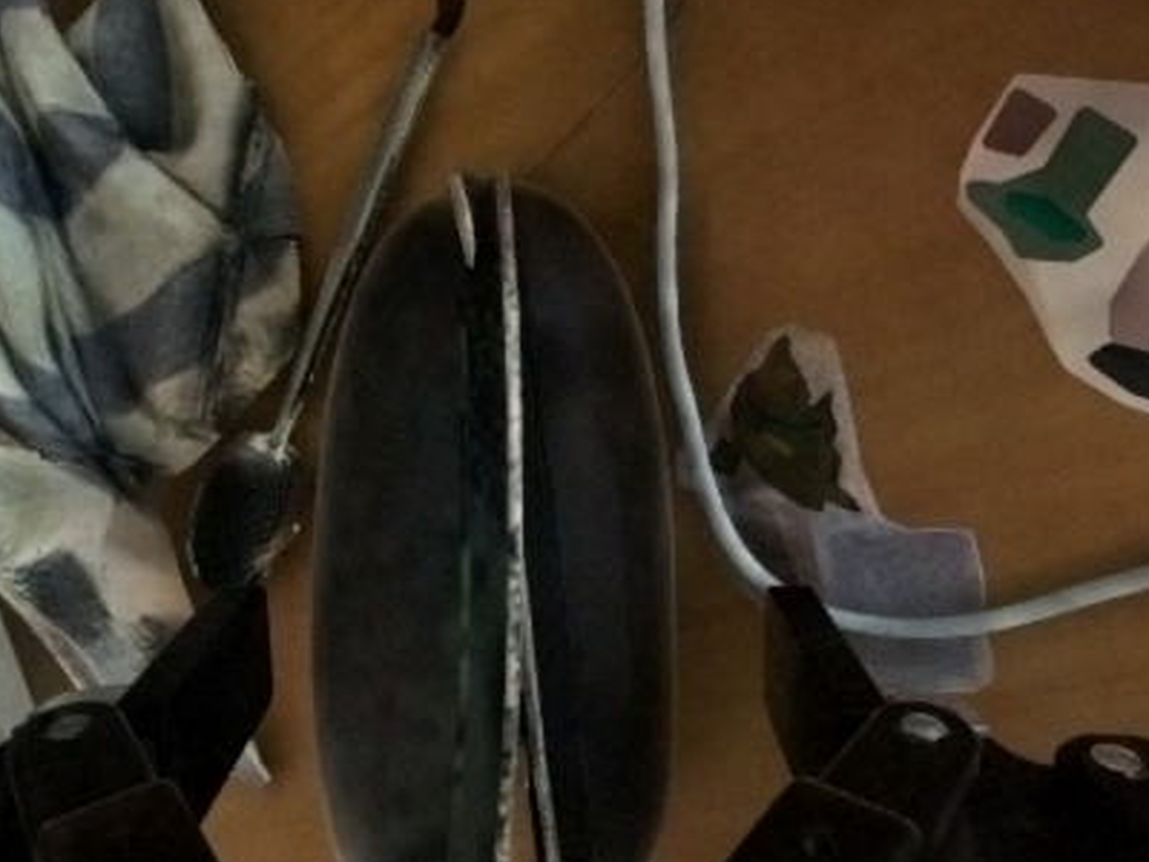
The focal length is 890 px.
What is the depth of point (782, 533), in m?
0.179
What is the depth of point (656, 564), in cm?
14.5
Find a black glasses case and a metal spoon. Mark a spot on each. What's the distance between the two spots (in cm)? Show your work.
Black glasses case: at (423, 530), depth: about 12.9 cm
Metal spoon: at (231, 504), depth: about 25.2 cm
Difference in the image plane: about 7.5 cm
Depth difference = 25.2 - 12.9 = 12.3 cm
Total distance = sqrt(difference in the image plane^2 + depth difference^2) = sqrt(7.5^2 + 12.3^2) = 14.4 cm
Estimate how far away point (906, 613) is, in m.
0.169
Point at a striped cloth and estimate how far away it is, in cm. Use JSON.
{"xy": [35, 219], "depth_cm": 22.8}
